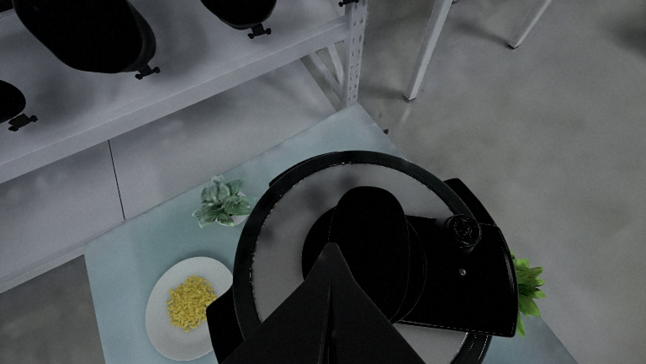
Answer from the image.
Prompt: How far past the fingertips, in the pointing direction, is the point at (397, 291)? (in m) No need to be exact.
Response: 0.04 metres.

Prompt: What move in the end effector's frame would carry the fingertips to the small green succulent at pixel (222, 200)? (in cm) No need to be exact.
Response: Left by 19 centimetres, down by 15 centimetres and forward by 28 centimetres.

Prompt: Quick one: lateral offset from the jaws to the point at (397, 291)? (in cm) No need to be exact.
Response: Right by 4 centimetres.

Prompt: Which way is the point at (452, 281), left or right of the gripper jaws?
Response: Right.

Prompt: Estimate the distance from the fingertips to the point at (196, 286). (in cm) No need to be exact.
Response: 42 centimetres.

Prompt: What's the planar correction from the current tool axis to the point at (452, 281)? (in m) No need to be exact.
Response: Right by 0.10 metres and down by 0.09 metres.

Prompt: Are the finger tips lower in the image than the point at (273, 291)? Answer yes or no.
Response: No.

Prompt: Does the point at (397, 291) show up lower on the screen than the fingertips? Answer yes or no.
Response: Yes.

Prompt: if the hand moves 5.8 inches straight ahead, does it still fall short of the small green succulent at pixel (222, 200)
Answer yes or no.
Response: Yes.

